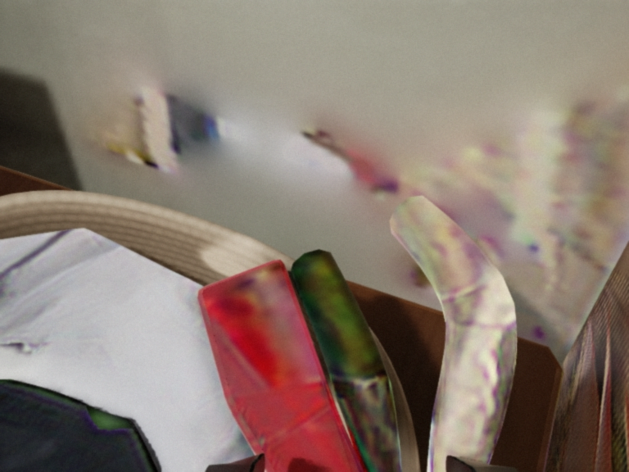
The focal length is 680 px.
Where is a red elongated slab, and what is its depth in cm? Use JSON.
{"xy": [290, 380], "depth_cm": 26.7}
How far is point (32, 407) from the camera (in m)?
0.264
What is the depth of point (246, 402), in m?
0.261
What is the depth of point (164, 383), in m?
0.276
